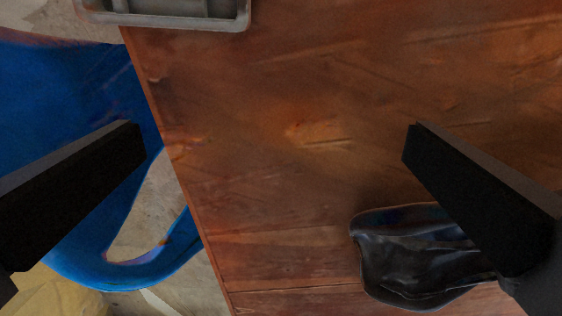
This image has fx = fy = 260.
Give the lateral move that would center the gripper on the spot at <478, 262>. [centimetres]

right by 20.0 cm

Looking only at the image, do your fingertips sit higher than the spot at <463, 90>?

no

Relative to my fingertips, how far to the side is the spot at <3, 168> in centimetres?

left by 27.3 cm

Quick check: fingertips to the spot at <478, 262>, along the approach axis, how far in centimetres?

11.3 cm

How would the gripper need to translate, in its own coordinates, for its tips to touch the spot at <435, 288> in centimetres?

right by 16.2 cm, then down by 21.2 cm, then forward by 10.7 cm

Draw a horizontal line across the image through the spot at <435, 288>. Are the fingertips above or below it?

above

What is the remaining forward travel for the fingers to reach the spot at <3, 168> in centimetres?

14.5 cm

